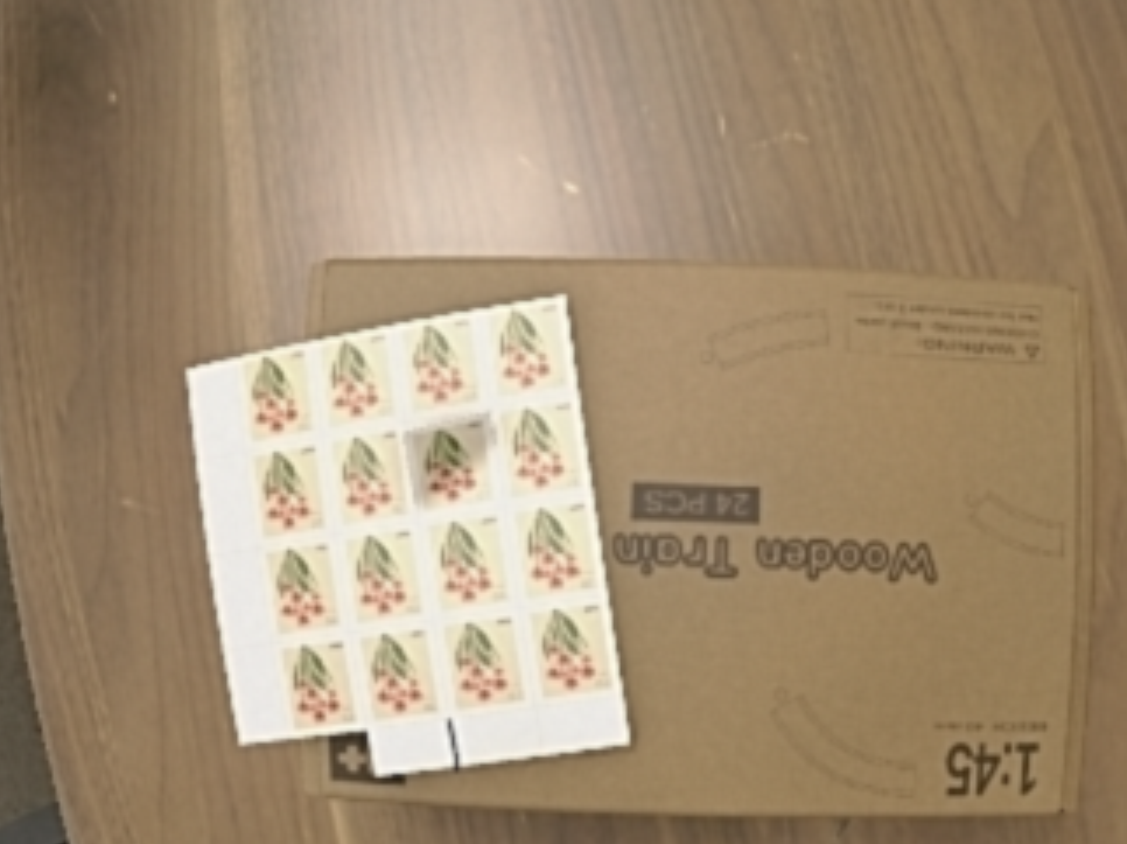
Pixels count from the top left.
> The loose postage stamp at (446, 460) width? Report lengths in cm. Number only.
2.2
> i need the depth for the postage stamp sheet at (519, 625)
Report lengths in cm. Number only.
26.5
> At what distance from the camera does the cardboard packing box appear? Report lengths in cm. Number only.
26.9
